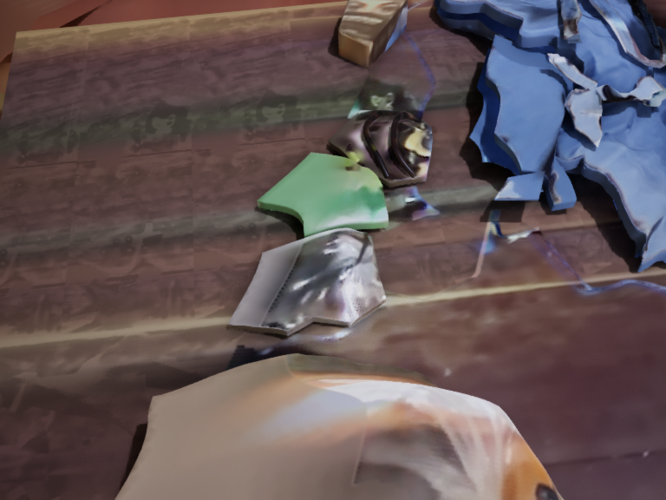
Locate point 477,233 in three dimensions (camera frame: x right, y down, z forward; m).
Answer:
(0.133, -0.015, 0.748)

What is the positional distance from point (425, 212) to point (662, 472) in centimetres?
30.2

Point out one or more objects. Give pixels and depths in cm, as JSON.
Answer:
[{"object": "brown small box", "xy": [364, 34], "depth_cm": 86.5}, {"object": "green packet", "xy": [336, 204], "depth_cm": 74.2}, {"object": "denim scrap", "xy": [587, 112], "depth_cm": 75.1}, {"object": "silvery plastic wrap", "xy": [286, 274], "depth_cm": 70.9}, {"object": "thin denim strip", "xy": [602, 5], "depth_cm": 81.0}]

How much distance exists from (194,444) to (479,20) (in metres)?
0.60

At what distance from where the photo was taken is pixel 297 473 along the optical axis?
51.1 centimetres

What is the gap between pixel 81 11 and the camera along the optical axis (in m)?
1.48

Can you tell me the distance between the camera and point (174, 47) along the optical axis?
3.002 ft

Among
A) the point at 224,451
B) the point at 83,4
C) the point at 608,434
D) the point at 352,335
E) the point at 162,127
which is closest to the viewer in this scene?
the point at 224,451

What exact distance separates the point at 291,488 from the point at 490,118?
453 mm

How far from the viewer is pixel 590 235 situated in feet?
2.44

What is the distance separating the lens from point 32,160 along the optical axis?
32.20 inches

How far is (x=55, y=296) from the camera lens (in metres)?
0.72

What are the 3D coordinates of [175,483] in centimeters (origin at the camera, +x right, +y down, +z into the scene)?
(-10.4, 15.4, 53.6)

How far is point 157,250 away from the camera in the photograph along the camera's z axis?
74.6 cm

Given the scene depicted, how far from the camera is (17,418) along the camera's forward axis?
65.0 cm

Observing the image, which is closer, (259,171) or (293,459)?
(293,459)

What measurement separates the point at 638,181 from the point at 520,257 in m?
0.12

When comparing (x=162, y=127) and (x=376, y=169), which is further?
(x=162, y=127)
